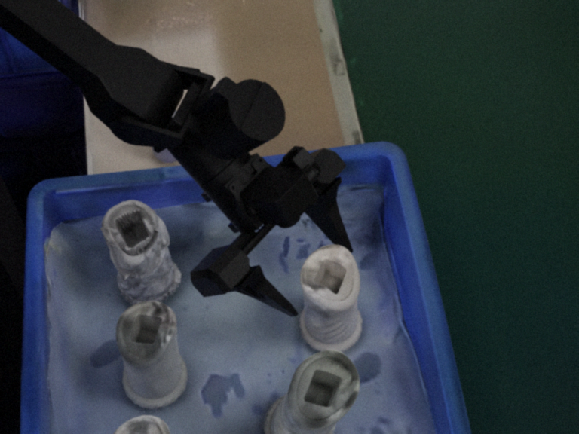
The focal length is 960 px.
Operator: Along the viewing direction, how far away is the spot at (273, 334)?
Robot: Depth: 103.0 centimetres.
Operator: What's the z-distance of the spot at (160, 351) from the camera?
Robot: The camera is 88.3 centimetres from the spot at (160, 351).
Operator: depth of the spot at (415, 65) relative to the hollow wrinkled sleeve at pixel (139, 256), how much more
Robot: About 31.4 centimetres.
Operator: What is the true 3D distance from the hollow wrinkled sleeve at pixel (139, 256) to the spot at (248, 212)?
Robot: Roughly 12.5 centimetres.
Operator: Say the depth of the spot at (357, 347).
Robot: The spot at (357, 347) sits about 102.1 centimetres away.
